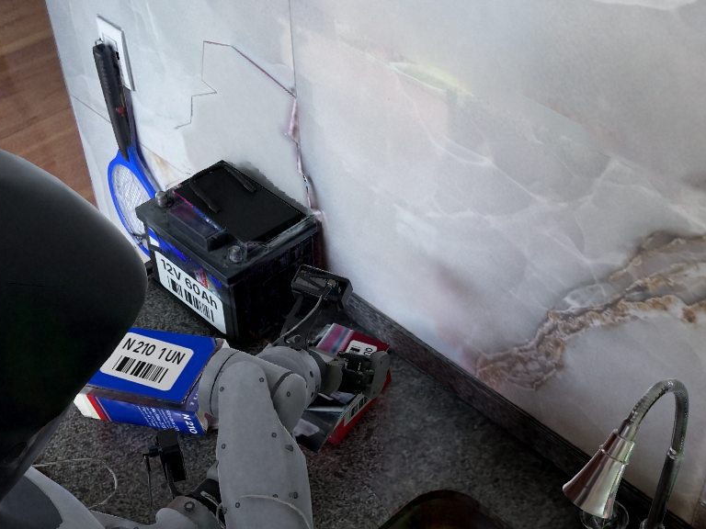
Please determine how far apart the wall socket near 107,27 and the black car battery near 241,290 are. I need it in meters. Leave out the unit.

0.6

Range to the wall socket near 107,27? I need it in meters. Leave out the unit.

1.7

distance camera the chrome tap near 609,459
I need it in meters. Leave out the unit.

0.9

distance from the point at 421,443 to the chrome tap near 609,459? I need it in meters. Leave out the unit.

0.4

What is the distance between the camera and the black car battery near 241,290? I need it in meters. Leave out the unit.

1.4

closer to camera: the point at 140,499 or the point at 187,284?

point at 140,499

